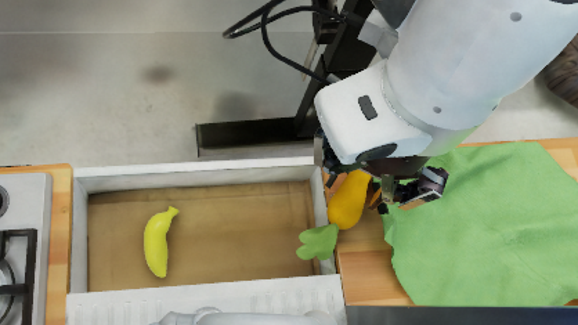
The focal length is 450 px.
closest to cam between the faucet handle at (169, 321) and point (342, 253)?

the faucet handle at (169, 321)

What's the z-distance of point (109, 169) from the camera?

about 57 cm

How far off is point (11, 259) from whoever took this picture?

about 48 cm

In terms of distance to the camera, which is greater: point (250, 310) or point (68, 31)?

point (68, 31)

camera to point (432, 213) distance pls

about 60 cm

